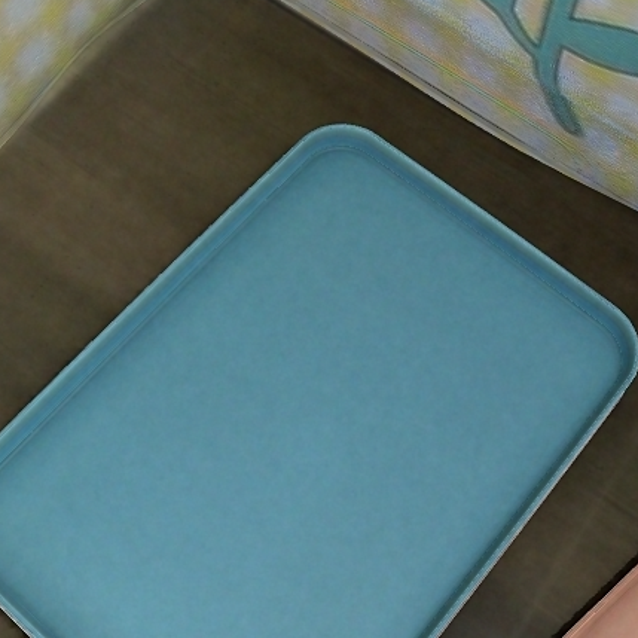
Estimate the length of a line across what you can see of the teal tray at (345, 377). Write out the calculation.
Physical size ≈ 21.9 cm
Opposite edges: (144, 290), (459, 605)
Size in the image = √((459 − 144)² + (605 − 290)²) = 445 px
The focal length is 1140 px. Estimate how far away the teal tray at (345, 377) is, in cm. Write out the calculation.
Distance = focal length × physical size / size in the image = 1140 × 21.9 / 445 = 56.1 cm
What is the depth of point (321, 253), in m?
0.608
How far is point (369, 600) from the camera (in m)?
0.531
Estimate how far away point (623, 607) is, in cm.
55.2
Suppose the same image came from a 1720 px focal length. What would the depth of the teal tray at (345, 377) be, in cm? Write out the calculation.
Distance = focal length × physical size / size in the image = 1720 × 21.9 / 445 = 84.6 cm
